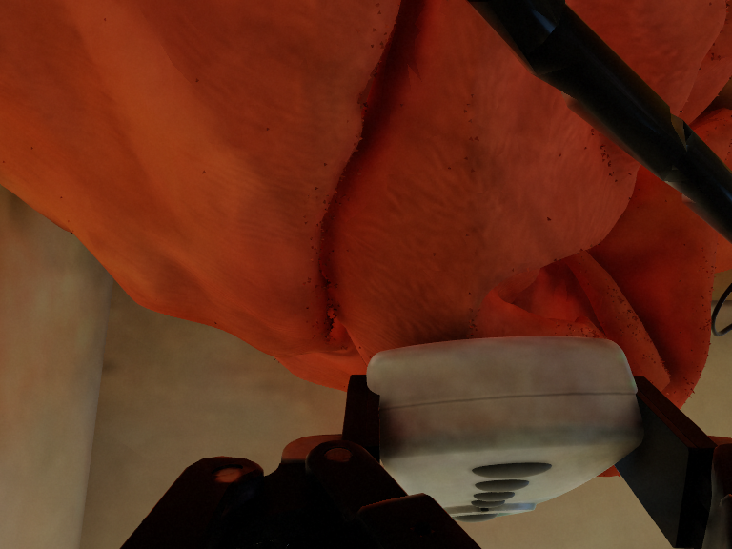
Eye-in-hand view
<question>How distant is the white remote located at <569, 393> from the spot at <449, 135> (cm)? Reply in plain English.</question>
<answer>About 6.0 cm.</answer>
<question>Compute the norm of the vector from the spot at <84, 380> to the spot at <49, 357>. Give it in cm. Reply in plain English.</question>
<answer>I'd say 6.4 cm.</answer>
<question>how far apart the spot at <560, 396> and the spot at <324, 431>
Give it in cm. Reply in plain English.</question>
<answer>Looks like 36.1 cm.</answer>
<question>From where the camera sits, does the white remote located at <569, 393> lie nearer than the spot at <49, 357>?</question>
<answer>yes</answer>
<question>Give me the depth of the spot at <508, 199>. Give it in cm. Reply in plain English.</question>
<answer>It's 14.6 cm away.</answer>
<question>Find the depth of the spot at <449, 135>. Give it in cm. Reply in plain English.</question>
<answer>I'd say 13.9 cm.</answer>
